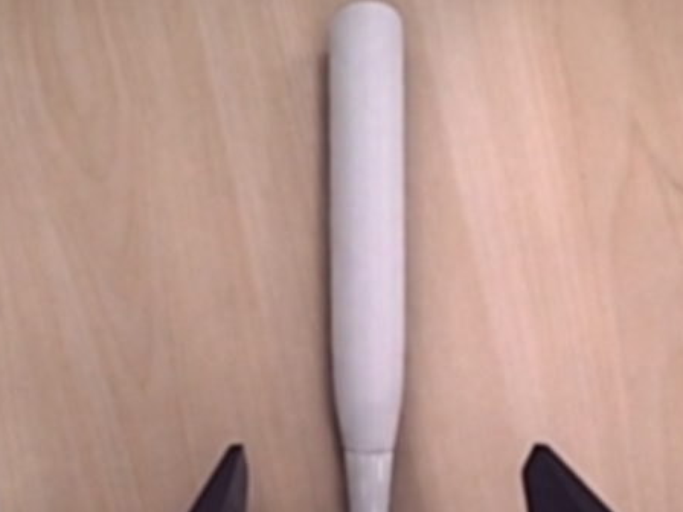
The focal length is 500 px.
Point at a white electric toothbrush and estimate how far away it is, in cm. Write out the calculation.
Position in the image: (366, 427)
Opposite edges: (334, 353), (402, 352)
Apparent size = sqrt((402 - 334)^2 + (353 - 352)^2) = 68 px
Physical size: about 2.2 cm
Distance from the camera = focal length * physical size / apparent size = 500 * 2.2 / 68 = 16.2 cm
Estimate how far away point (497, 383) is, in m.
0.18
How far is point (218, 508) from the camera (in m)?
0.10
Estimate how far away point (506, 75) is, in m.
0.18
